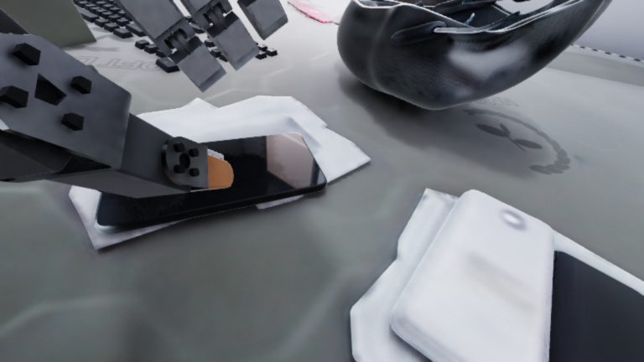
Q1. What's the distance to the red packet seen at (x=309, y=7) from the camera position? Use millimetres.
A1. about 722 millimeters

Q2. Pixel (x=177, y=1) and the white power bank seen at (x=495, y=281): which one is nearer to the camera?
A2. the white power bank seen at (x=495, y=281)

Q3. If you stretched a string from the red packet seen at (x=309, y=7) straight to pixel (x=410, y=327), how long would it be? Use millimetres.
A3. about 843 millimeters

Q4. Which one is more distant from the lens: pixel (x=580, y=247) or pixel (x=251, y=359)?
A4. pixel (x=580, y=247)

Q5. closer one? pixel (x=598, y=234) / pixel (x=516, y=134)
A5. pixel (x=598, y=234)

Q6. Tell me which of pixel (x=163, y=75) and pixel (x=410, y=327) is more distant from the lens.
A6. pixel (x=163, y=75)

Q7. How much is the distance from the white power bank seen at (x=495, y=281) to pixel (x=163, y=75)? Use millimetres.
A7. about 429 millimeters

